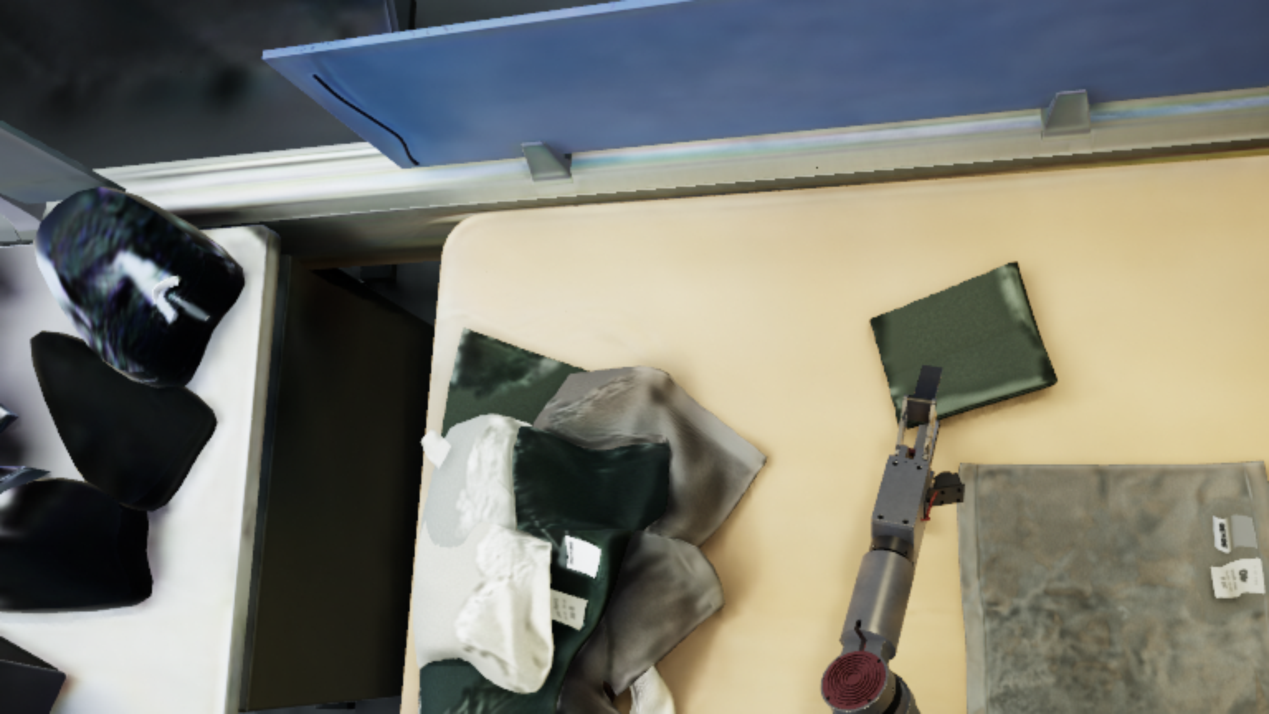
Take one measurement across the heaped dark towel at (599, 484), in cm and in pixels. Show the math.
Physical size ≈ 17.2 cm
Edge pixels: (512, 478), (668, 490)
Size in pixels = √((668 − 512)² + (490 − 478)²) = 156 px
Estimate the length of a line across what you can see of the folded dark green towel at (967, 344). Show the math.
Physical size ≈ 16.9 cm
Edge pixels: (884, 373), (1035, 322)
Size in pixels = √((1035 − 884)² + (373 − 322)²) = 159 px
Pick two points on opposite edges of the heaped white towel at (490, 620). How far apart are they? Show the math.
Physical size ≈ 14.9 cm
Edge pixels: (479, 672), (512, 530)
Size in pixels = √((512 − 479)² + (672 − 530)²) = 146 px
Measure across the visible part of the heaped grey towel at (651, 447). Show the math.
Physical size ≈ 24.9 cm
Edge pixels: (568, 376), (730, 514)
Size in pixels = √((730 − 568)² + (514 − 376)²) = 213 px
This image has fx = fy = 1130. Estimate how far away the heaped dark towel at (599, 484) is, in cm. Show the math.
Depth = focal length × physical size ÷ size in pixels = 1130 × 17.2 ÷ 156 = 124.6 cm
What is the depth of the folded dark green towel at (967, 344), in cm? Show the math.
Depth = focal length × physical size ÷ size in pixels = 1130 × 16.9 ÷ 159 = 120.1 cm
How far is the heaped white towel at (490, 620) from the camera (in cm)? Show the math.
Depth = focal length × physical size ÷ size in pixels = 1130 × 14.9 ÷ 146 = 115.3 cm
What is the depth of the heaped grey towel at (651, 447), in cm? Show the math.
Depth = focal length × physical size ÷ size in pixels = 1130 × 24.9 ÷ 213 = 132.1 cm
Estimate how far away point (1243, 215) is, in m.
1.209
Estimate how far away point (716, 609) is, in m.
1.237
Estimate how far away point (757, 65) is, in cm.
111.6
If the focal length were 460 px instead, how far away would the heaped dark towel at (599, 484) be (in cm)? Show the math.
Depth = focal length × physical size ÷ size in pixels = 460 × 17.2 ÷ 156 = 50.7 cm
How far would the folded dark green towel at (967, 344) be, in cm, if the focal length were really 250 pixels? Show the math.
Depth = focal length × physical size ÷ size in pixels = 250 × 16.9 ÷ 159 = 26.6 cm
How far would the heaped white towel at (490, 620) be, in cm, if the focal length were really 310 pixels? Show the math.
Depth = focal length × physical size ÷ size in pixels = 310 × 14.9 ÷ 146 = 31.6 cm
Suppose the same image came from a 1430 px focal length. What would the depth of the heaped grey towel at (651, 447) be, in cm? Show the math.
Depth = focal length × physical size ÷ size in pixels = 1430 × 24.9 ÷ 213 = 167.2 cm
